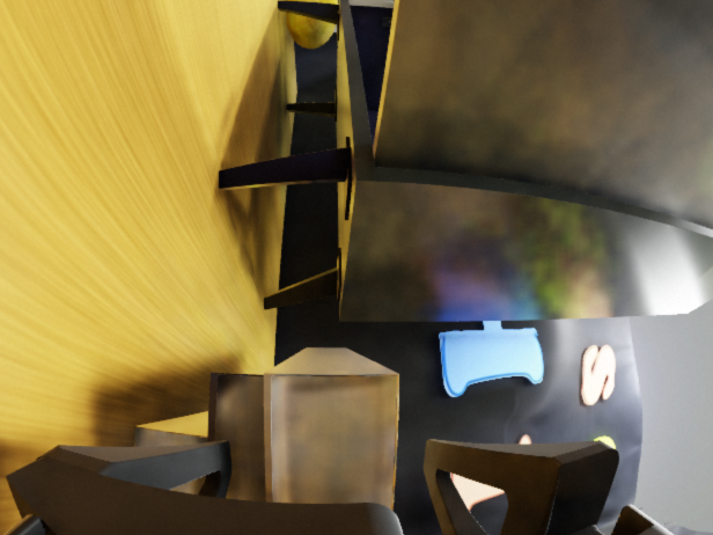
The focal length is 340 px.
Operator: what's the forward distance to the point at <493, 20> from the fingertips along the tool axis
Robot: Around 1.7 centimeters to go.
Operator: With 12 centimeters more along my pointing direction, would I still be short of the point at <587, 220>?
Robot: yes
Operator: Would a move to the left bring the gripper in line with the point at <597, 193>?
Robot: no
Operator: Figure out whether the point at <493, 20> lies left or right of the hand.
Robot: Right for the point at <493, 20>.
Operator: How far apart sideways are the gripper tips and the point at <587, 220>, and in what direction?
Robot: It's 26.7 centimeters to the right.
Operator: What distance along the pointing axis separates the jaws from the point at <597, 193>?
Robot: Around 14.7 centimeters forward.
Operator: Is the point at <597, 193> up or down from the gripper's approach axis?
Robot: Go up.
